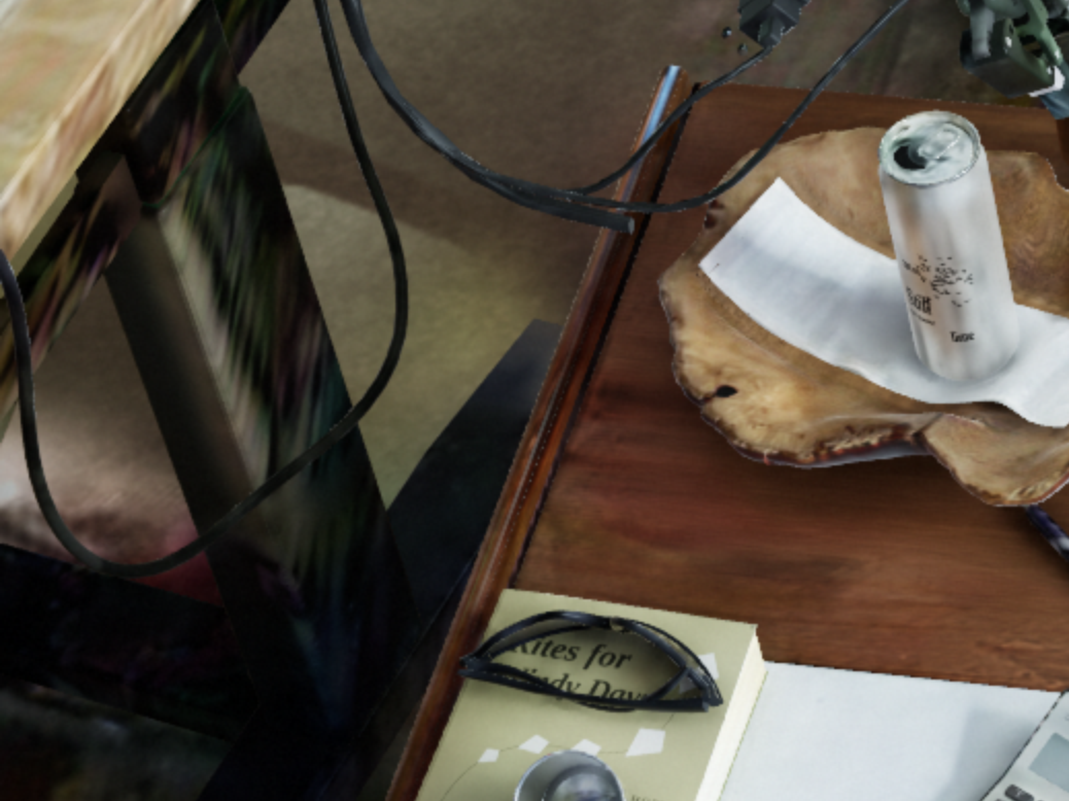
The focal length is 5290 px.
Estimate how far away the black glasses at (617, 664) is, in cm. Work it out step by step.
True size ≈ 12.0 cm
Edges: (488, 639), (716, 684)
Size in pixels = √((716 - 488)² + (684 - 639)²) = 232 px
Distance from the camera = focal length · true size / size in pixels = 5290 · 12.0 / 232 = 273.6 cm
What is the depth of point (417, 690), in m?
3.089
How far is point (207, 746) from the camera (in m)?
3.208
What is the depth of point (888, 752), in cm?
263.4
